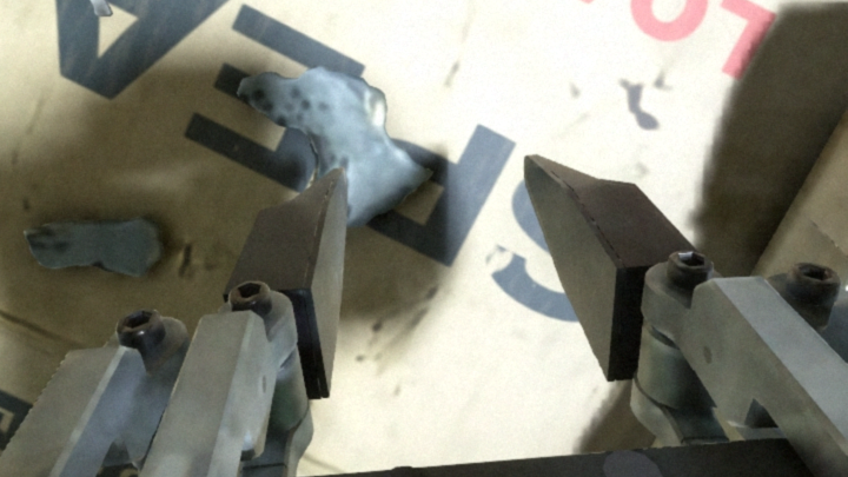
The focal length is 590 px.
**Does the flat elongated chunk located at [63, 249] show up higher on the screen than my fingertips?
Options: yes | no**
no

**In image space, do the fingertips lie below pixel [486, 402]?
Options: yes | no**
no

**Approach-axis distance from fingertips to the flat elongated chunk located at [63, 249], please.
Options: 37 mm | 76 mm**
37 mm

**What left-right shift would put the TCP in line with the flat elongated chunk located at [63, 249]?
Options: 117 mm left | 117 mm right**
117 mm left

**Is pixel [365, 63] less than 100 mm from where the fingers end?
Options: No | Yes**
Yes

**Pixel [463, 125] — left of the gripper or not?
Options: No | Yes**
No

